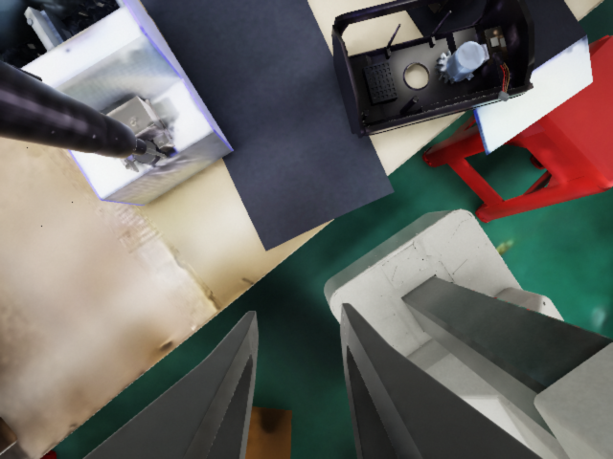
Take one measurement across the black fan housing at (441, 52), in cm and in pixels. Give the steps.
True size: about 19.4 cm
Edges: (337, 79), (534, 29)
Size in pixels = sqrt((534 - 337)^2 + (79 - 29)^2) = 203 px
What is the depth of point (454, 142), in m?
0.925
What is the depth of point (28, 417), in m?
0.341
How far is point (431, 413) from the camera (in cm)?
5.2
